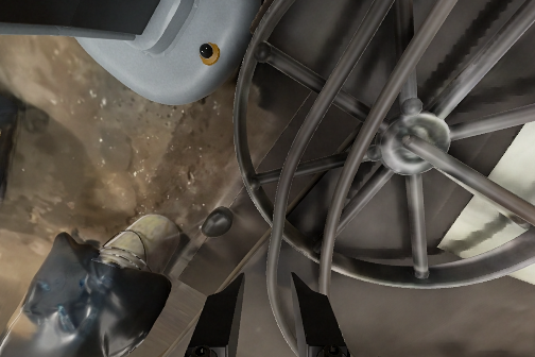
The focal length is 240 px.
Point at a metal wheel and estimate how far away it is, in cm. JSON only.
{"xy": [417, 147], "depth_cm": 9.3}
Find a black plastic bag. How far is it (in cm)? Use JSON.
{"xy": [102, 317], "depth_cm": 81.4}
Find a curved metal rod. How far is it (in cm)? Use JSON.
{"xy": [340, 192], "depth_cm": 10.7}
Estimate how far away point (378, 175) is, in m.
0.111
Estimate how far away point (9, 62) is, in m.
1.062
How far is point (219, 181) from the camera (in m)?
1.165
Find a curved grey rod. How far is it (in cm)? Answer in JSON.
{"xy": [352, 52], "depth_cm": 8.5}
